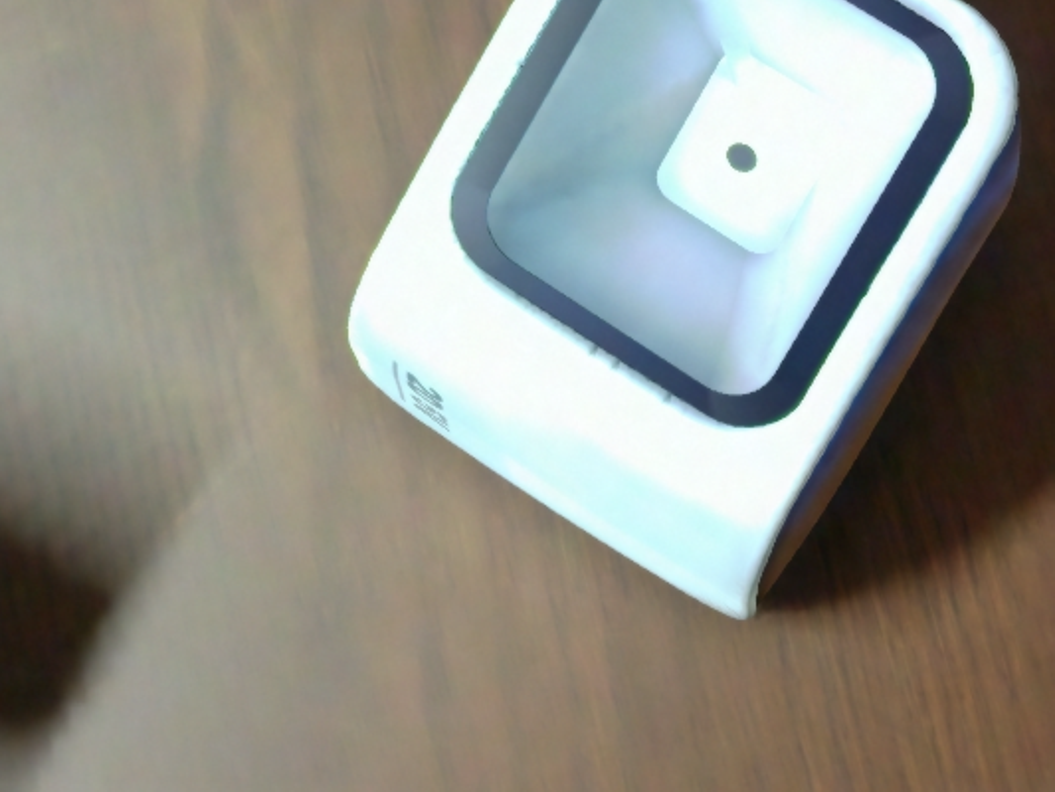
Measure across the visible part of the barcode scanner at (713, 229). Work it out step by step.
Physical size ≈ 9.3 cm
Endpoints: (467, 83), (918, 351)
Size in pixels = sqrt((918 - 467)^2 + (351 - 83)^2) = 525 px
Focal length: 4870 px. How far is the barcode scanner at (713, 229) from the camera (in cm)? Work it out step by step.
Depth = focal length * physical size / size in pixels = 4870 * 9.3 / 525 = 86.3 cm
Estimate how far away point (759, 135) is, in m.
0.886
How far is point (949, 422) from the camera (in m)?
0.913
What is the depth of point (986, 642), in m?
0.905
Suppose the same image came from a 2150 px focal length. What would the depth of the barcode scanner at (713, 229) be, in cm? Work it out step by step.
Depth = focal length * physical size / size in pixels = 2150 * 9.3 / 525 = 38.1 cm
